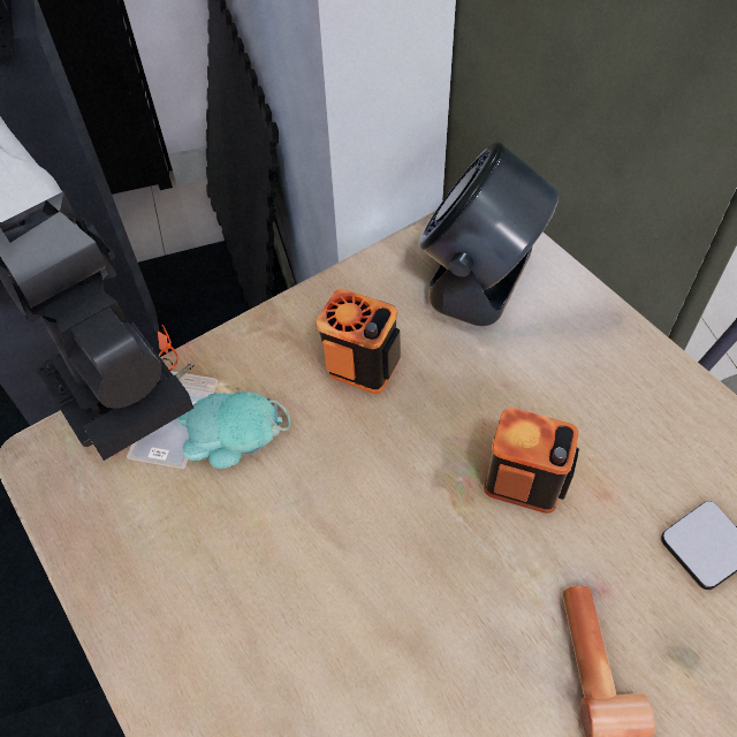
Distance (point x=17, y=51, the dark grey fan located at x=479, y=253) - 84.2 cm
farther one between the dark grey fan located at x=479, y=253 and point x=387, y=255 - point x=387, y=255
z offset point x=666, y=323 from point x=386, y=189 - 55.6 cm
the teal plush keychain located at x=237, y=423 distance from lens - 82.9 cm
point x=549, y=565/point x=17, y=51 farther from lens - point x=17, y=51
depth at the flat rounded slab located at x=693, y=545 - 77.3 cm
